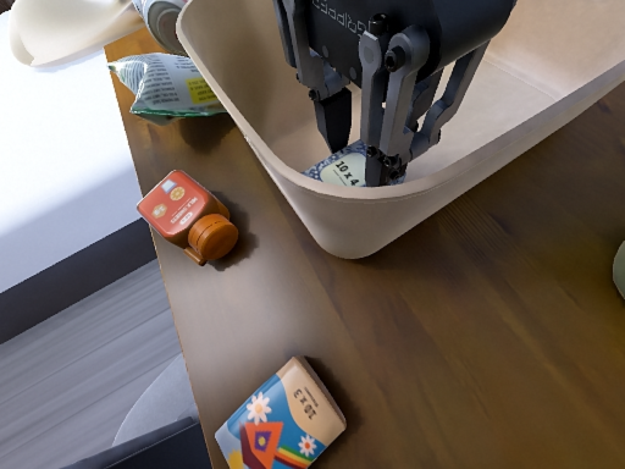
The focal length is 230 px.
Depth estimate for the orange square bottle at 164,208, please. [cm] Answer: 19.3 cm
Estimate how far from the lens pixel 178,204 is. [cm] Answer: 19.2 cm
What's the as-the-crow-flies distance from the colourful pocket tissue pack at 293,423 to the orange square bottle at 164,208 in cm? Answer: 18.2 cm
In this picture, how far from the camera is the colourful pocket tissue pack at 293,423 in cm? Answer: 13.5 cm
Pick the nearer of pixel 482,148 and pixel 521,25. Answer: Pixel 482,148
